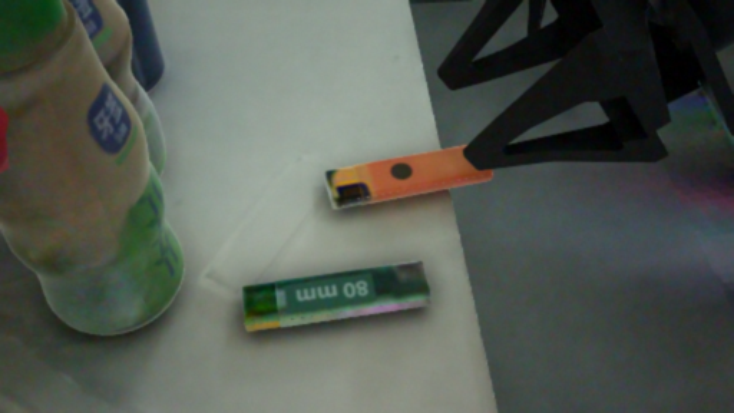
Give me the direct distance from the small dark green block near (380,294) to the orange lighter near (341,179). Approx. 67 mm
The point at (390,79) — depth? Approx. 413 mm
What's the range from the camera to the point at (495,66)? Approx. 345 mm
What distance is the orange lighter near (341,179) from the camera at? Approx. 355 mm
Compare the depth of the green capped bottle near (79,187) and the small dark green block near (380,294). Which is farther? The small dark green block
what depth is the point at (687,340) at Approx. 385 mm
